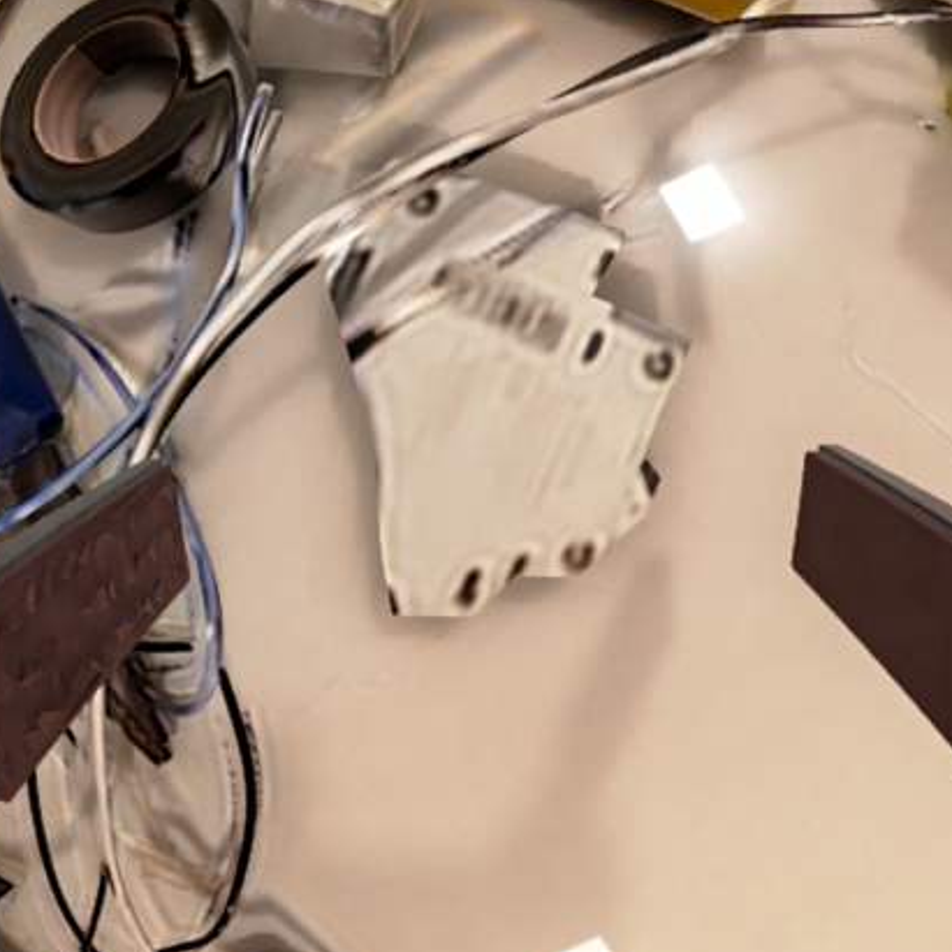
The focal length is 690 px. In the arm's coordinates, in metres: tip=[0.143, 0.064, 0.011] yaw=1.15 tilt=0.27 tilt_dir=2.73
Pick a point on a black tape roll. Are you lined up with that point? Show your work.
Black tape roll: pixel (186, 165)
Where the gripper would land: (492, 505)
Gap right in the image: about -0.063 m
Gap up in the image: about 0.074 m
Image right, in the arm's axes = (cos(yaw), sin(yaw)) = (cos(1.15), sin(1.15)) = (0.408, 0.913)
Image up, in the arm's axes = (-sin(yaw), cos(yaw)) = (-0.913, 0.408)
Move = gap right * image right + gap up * image up = -0.063 * (0.408, 0.913) + 0.074 * (-0.913, 0.408) = (-0.093, -0.027) m
New position = tip + move = (0.143, 0.064) + (-0.093, -0.027) = (0.050, 0.037) m
Length of the move = sqrt((-0.093)^2 + (-0.027)^2) = 0.097 m
Lined up (within 0.02 m)? 0.097 >= 0.02, so no
